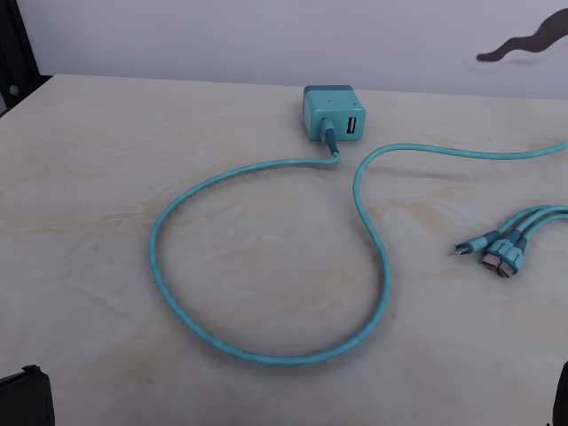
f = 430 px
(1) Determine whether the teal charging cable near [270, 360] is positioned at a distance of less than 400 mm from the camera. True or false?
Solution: true
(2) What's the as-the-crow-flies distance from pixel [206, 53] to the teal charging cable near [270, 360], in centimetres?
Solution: 35.5
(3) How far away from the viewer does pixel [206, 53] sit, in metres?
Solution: 0.440
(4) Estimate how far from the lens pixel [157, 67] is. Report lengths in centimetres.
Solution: 45.0
